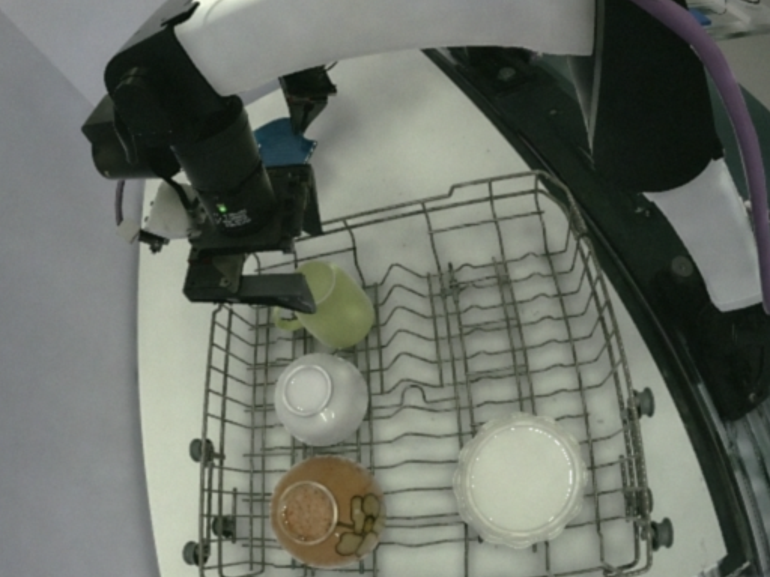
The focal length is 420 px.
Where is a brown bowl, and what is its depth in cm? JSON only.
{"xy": [322, 490], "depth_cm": 39.0}
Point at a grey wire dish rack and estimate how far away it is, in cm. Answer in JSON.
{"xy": [191, 556], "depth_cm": 38.6}
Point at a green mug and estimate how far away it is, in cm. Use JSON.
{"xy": [340, 311], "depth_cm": 44.6}
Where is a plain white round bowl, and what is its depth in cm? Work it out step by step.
Location: (318, 406)
Edges: (288, 365), (353, 431)
Apparent size = √((353 − 288)² + (431 − 365)²) = 93 px
True size ≈ 10.6 cm
Distance = focal length × true size / apparent size = 420 × 10.6 / 93 = 47.9 cm
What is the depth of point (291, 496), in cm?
39.9
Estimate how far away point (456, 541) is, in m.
0.387
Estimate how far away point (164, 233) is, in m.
0.331
